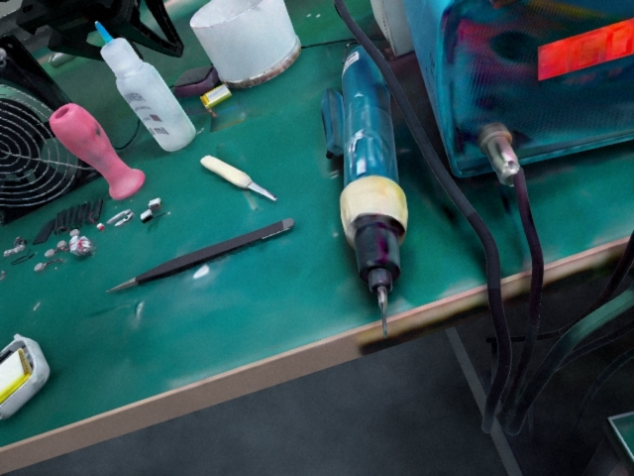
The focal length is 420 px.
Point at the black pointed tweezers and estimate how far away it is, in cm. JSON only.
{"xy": [172, 264], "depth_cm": 26.9}
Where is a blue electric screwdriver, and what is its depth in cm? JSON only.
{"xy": [367, 205], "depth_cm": 20.0}
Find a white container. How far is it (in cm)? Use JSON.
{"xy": [257, 41], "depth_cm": 37.2}
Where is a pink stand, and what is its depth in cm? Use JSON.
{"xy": [63, 124], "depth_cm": 29.8}
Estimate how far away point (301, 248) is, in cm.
24.9
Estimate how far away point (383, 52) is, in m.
0.361
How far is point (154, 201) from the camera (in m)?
0.324
